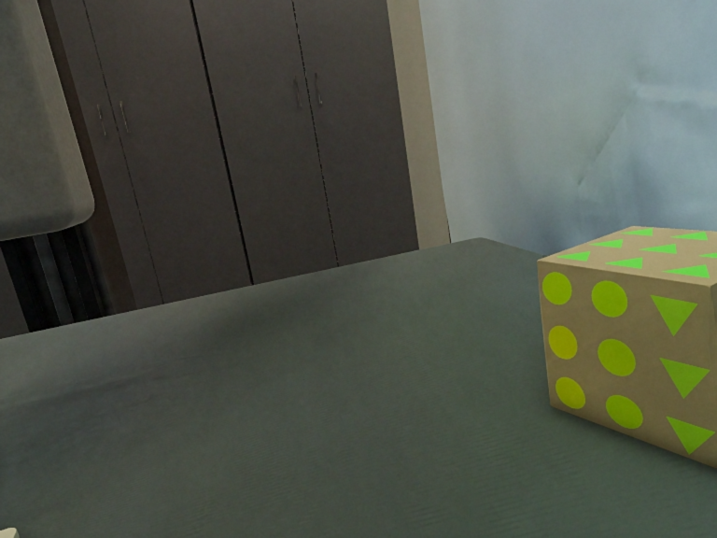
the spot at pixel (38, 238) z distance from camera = 58.3 centimetres
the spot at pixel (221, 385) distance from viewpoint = 25.4 centimetres
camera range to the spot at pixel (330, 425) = 20.2 centimetres
